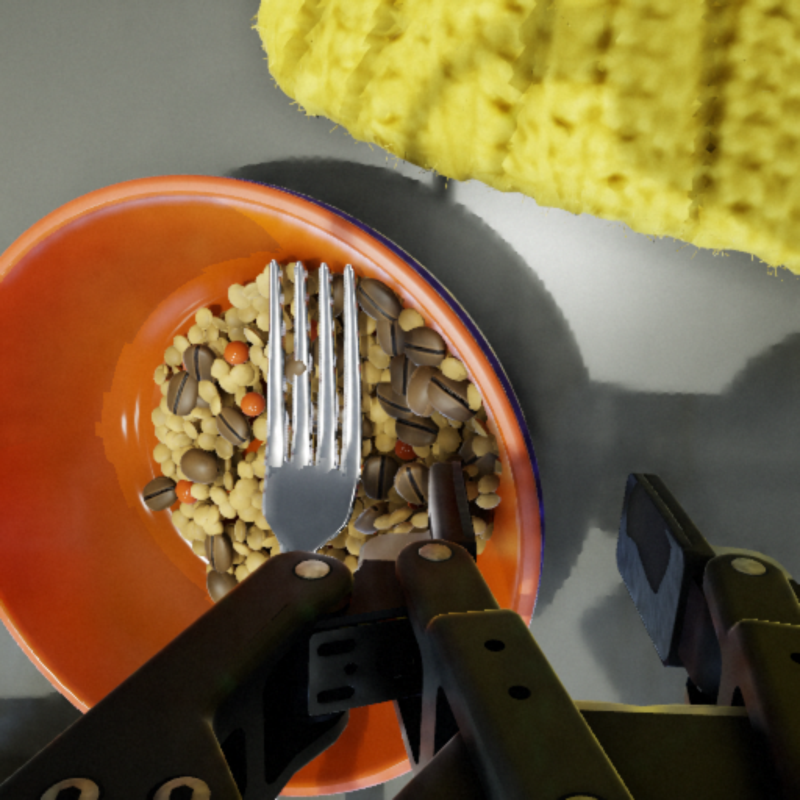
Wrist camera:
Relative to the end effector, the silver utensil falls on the left.
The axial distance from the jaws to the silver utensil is twenty-five millimetres.
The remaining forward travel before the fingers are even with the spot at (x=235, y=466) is forty-four millimetres.
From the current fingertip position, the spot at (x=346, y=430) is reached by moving forty-two millimetres to the left, nine millimetres up and twenty-five millimetres forward.
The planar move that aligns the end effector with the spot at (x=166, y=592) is ninety-five millimetres to the left and forty-six millimetres down.
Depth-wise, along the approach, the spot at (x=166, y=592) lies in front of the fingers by forty-four millimetres.
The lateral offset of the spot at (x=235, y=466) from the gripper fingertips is seventy-three millimetres to the left.
